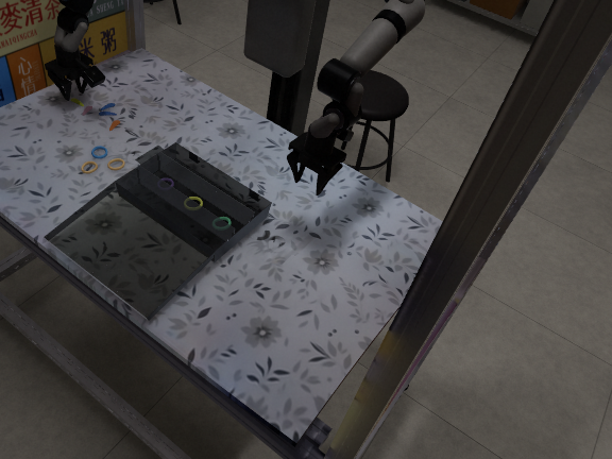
sensor-to-spot at pixel x=430, y=400 distance (feet) = 6
straight-line distance the spot at pixel x=222, y=51 to the grey transparent storage box @ x=152, y=242 (feet) = 7
distant one of the spot at pixel x=512, y=266, the grey transparent storage box @ x=152, y=242 = spot at pixel x=512, y=266
the spot at pixel x=222, y=51 vs the spot at pixel x=186, y=103 depth delta (feet) = 5
the spot at pixel x=512, y=266 → the spot at pixel x=186, y=103 length (feet) = 5
